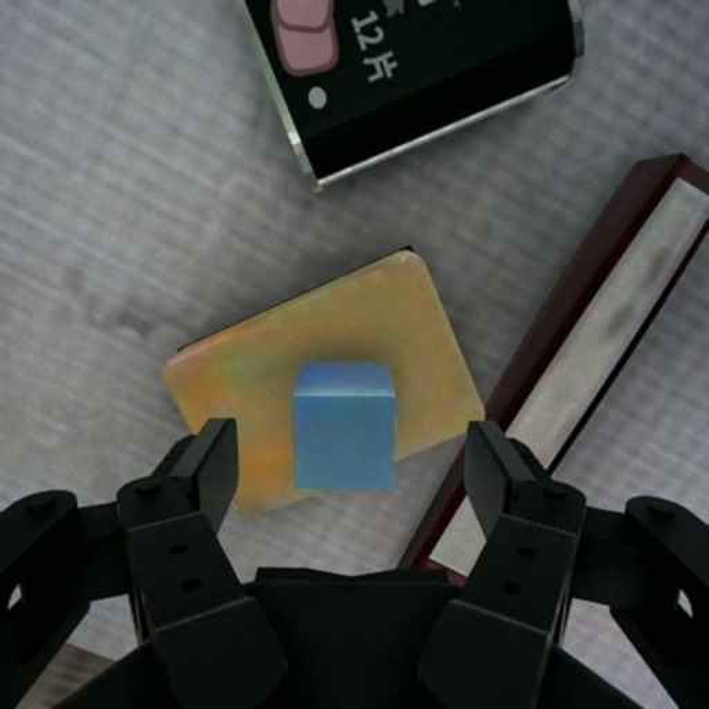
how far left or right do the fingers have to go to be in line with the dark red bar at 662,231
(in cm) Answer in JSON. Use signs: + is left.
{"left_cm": -11.2}
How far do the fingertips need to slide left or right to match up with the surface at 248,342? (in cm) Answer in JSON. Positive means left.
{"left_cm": 3.8}
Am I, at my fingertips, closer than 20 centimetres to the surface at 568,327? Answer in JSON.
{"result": true}
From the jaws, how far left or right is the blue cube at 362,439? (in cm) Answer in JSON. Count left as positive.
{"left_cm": -0.3}
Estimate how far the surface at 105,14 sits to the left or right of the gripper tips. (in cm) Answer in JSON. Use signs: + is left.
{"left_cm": 9.1}
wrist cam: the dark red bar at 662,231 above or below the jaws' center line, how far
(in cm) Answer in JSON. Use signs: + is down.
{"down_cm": -5.9}
